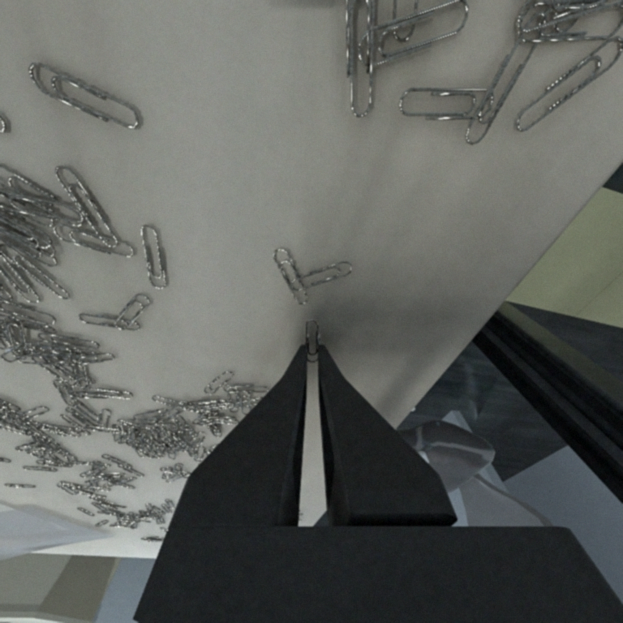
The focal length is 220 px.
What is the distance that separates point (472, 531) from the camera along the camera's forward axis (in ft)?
0.12

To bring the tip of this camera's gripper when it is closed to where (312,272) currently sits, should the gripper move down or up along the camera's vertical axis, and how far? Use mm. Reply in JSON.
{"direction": "up", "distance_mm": 39}

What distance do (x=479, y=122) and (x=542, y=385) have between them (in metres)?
0.55

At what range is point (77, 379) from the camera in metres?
0.14

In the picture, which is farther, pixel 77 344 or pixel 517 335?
pixel 517 335

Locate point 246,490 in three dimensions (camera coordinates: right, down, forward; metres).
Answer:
(-0.012, 0.033, 0.041)

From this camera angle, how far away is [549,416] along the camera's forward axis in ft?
1.29

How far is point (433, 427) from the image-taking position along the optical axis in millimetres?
696

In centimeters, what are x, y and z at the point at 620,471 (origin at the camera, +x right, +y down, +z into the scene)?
(44.1, 22.8, 31.5)

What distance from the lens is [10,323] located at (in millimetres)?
110

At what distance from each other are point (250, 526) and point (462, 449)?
2.938ft

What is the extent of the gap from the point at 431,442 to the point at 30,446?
838 mm

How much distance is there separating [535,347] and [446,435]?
39.3cm

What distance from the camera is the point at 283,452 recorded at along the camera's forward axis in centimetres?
4.9

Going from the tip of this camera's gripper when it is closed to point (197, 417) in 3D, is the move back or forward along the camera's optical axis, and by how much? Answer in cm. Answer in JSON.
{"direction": "forward", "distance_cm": 3.9}

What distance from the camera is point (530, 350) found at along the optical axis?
0.44 m

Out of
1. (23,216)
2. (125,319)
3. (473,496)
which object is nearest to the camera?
(23,216)

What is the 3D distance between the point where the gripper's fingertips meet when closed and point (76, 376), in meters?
0.14

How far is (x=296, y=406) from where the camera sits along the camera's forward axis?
0.07 meters

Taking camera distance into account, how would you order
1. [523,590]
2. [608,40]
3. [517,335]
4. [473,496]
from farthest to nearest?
1. [473,496]
2. [517,335]
3. [608,40]
4. [523,590]

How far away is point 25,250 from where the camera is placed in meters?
0.09

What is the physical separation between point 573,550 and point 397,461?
26mm

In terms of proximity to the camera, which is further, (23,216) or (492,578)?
(23,216)

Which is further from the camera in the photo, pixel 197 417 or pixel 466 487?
pixel 466 487

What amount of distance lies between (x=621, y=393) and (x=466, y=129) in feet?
1.87

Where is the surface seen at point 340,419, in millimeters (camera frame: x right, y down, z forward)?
(8, 29, 59)

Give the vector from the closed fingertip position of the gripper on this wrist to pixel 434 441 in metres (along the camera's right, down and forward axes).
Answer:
(0.380, 0.381, 0.566)
